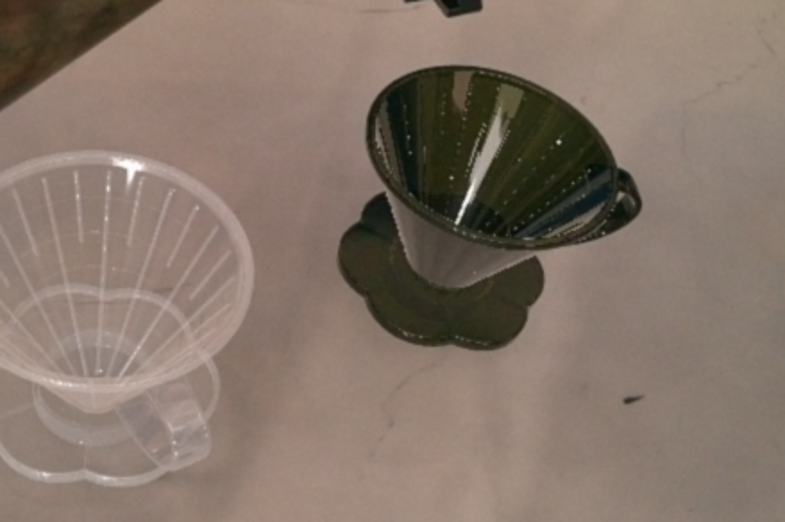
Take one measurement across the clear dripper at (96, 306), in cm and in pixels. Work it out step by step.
True span ≈ 12.4 cm
Opposite edges: (96, 150), (96, 482)
Span in the image = 482 − 150 = 332 px
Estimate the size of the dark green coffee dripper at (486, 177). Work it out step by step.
True span ≈ 12.3 cm
Opposite edges: (365, 300), (563, 99)
Span in the image = √((563 − 365)² + (300 − 99)²) = 282 px
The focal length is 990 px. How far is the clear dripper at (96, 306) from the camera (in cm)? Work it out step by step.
Depth = focal length × true span ÷ span in the image = 990 × 12.4 ÷ 332 = 37.0 cm
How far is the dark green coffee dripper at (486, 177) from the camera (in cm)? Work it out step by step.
Depth = focal length × true span ÷ span in the image = 990 × 12.3 ÷ 282 = 43.2 cm
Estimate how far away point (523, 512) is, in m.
0.404
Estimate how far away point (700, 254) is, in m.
0.514
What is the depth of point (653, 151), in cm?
56.1
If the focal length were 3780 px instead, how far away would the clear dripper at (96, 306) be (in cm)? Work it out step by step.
Depth = focal length × true span ÷ span in the image = 3780 × 12.4 ÷ 332 = 141.2 cm
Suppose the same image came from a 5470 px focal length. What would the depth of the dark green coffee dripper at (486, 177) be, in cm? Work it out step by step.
Depth = focal length × true span ÷ span in the image = 5470 × 12.3 ÷ 282 = 238.6 cm
